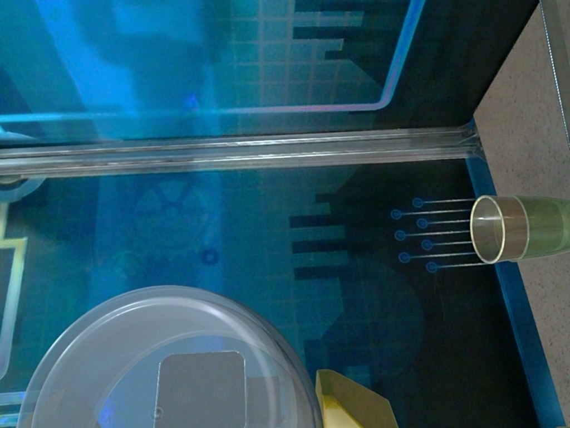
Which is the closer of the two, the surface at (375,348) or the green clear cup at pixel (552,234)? green clear cup at pixel (552,234)
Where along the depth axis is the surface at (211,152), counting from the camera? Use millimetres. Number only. 802
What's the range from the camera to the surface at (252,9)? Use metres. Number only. 0.604
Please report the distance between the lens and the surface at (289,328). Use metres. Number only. 0.718
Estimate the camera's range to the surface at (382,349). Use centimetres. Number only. 70.9
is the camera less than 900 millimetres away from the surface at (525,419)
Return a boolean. true
